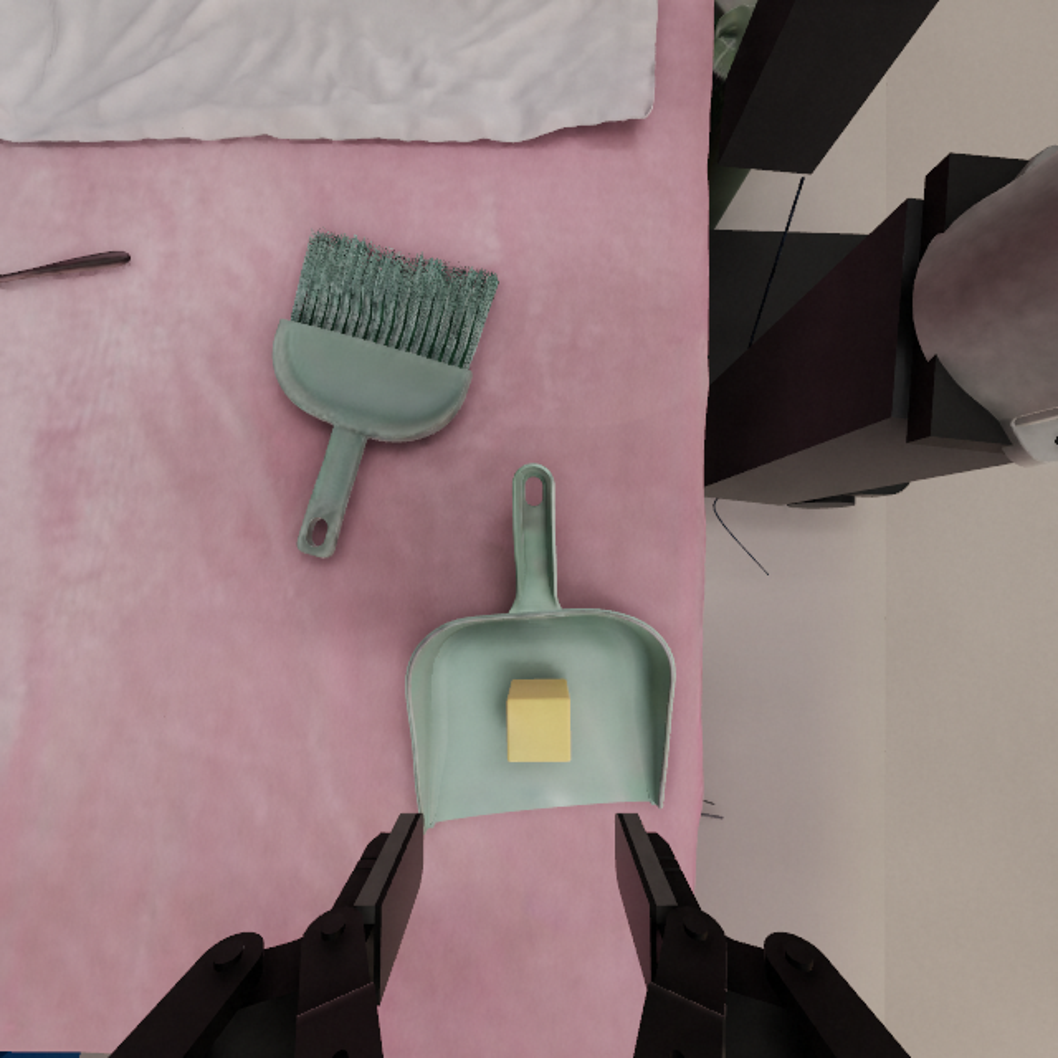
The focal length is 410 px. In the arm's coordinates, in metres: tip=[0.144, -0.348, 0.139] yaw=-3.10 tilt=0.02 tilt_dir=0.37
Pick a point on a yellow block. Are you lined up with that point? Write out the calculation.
Yellow block: pixel (541, 736)
Going straight down, the gripper lands at: (525, 738)
Gap right in the picture ≈ 0.008 m
Gap up in the picture ≈ 0.002 m
Picture right, in the arm's axes = (cos(yaw), sin(yaw)) = (cos(-3.10), sin(-3.10)) = (-0.999, -0.042)
Picture up, in the arm's axes = (-sin(yaw), cos(yaw)) = (0.042, -0.999)
Move = gap right · picture right + gap up · picture up = 0.008 · (-0.999, -0.042) + 0.002 · (0.042, -0.999) = (-0.008, -0.002) m
Target = tip + move = (0.144, -0.348) + (-0.008, -0.002) = (0.136, -0.350) m
Length of the move = √((-0.008)² + (-0.002)²) = 0.008 m
Lined up (within 0.02 m)? 0.008 < 0.02, so yes
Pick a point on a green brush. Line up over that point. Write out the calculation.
Green brush: pixel (405, 356)
Going straight down, the gripper lands at: (525, 738)
Gap right in the picture ≈ -0.071 m
Gap up in the picture ≈ 0.208 m
Picture right, in the arm's axes = (cos(yaw), sin(yaw)) = (cos(-3.10), sin(-3.10)) = (-0.999, -0.042)
Picture up, in the arm's axes = (-sin(yaw), cos(yaw)) = (0.042, -0.999)
Move = gap right · picture right + gap up · picture up = -0.071 · (-0.999, -0.042) + 0.208 · (0.042, -0.999) = (0.080, -0.205) m
Target = tip + move = (0.144, -0.348) + (0.080, -0.205) = (0.224, -0.553) m
Length of the move = √(0.080² + (-0.205)²) = 0.220 m
Already lined up (within 0.02 m)? 0.220 ≥ 0.02, so no
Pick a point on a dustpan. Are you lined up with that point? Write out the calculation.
Dustpan: pixel (605, 744)
Going straight down, the gripper lands at: (525, 738)
Gap right in the picture ≈ 0.046 m
Gap up in the picture ≈ -0.018 m
Picture right, in the arm's axes = (cos(yaw), sin(yaw)) = (cos(-3.10), sin(-3.10)) = (-0.999, -0.042)
Picture up, in the arm's axes = (-sin(yaw), cos(yaw)) = (0.042, -0.999)
Move = gap right · picture right + gap up · picture up = 0.046 · (-0.999, -0.042) + (-0.018) · (0.042, -0.999) = (-0.047, 0.016) m
Target = tip + move = (0.144, -0.348) + (-0.047, 0.016) = (0.097, -0.332) m
Length of the move = √((-0.047)² + 0.016²) = 0.050 m
Lined up (within 0.02 m)? 0.050 ≥ 0.02, so no
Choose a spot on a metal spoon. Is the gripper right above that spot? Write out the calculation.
Metal spoon: pixel (45, 270)
Going straight down, the gripper lands at: (525, 738)
Gap right in the picture ≈ -0.301 m
Gap up in the picture ≈ 0.268 m
Picture right, in the arm's axes = (cos(yaw), sin(yaw)) = (cos(-3.10), sin(-3.10)) = (-0.999, -0.042)
Picture up, in the arm's axes = (-sin(yaw), cos(yaw)) = (0.042, -0.999)
Move = gap right · picture right + gap up · picture up = -0.301 · (-0.999, -0.042) + 0.268 · (0.042, -0.999) = (0.312, -0.255) m
Target = tip + move = (0.144, -0.348) + (0.312, -0.255) = (0.456, -0.603) m
Length of the move = √(0.312² + (-0.255)²) = 0.403 m
Lined up (within 0.02 m)? 0.403 ≥ 0.02, so no
